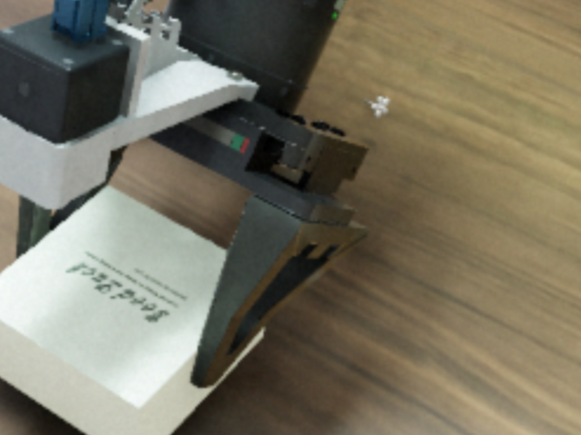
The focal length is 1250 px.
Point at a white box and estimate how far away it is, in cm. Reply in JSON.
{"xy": [111, 370], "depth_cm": 42.5}
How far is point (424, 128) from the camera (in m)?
0.597
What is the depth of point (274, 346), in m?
0.502
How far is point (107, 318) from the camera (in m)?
0.441
